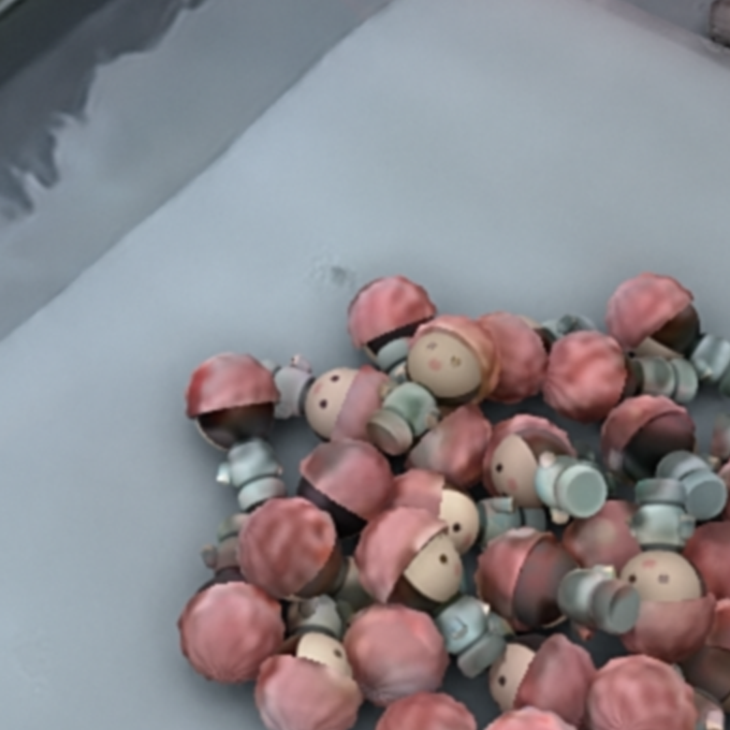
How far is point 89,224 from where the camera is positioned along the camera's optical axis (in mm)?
328

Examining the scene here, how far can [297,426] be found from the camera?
30.0 centimetres

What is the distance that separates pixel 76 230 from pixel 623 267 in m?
0.127

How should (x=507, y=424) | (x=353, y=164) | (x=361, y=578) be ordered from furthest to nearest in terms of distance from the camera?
(x=353, y=164)
(x=507, y=424)
(x=361, y=578)

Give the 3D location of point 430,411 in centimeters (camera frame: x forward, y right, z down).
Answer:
(27.9, 1.3, 0.9)

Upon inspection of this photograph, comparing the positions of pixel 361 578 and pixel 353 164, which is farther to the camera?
pixel 353 164

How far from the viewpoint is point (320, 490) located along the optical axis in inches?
10.76

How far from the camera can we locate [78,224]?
328mm

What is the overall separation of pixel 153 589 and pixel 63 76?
0.144 m

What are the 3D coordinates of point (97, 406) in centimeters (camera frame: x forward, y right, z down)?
(29.9, -5.7, 0.9)

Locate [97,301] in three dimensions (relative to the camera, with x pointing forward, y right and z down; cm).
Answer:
(31.4, -6.0, -1.4)

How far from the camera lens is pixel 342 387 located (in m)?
0.285

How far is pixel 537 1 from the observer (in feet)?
1.240

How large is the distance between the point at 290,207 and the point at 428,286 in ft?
0.127

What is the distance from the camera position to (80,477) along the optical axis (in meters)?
0.290

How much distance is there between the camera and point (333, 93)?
354 mm

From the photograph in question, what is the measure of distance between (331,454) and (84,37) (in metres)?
0.150

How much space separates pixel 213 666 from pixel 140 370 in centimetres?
7.5

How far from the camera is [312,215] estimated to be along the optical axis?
33.2 cm

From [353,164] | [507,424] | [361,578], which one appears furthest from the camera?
[353,164]

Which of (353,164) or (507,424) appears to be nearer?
(507,424)

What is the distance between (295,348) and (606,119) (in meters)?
0.105
